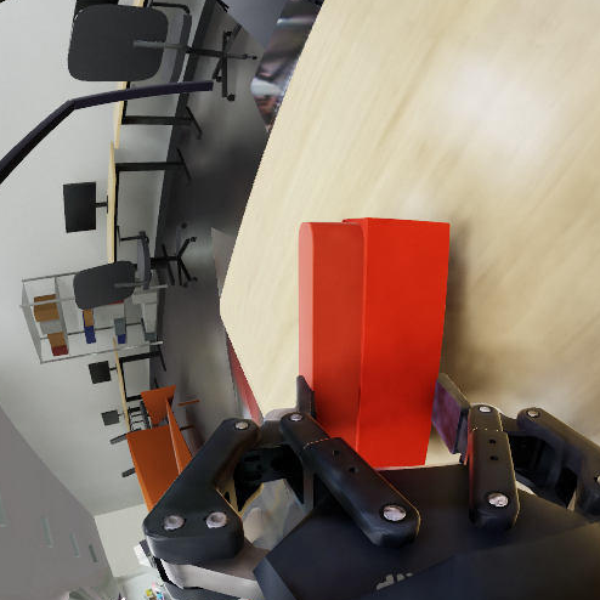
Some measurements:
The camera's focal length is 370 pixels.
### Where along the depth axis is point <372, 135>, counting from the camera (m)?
0.207 metres, roughly.

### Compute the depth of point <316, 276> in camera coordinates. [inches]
About 5.5 inches.

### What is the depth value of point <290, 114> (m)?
Somewhere near 0.280 metres.

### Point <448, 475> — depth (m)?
It's roughly 0.089 metres from the lens.

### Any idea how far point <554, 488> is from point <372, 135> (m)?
Roughly 0.204 metres.

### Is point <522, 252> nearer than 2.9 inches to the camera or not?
No

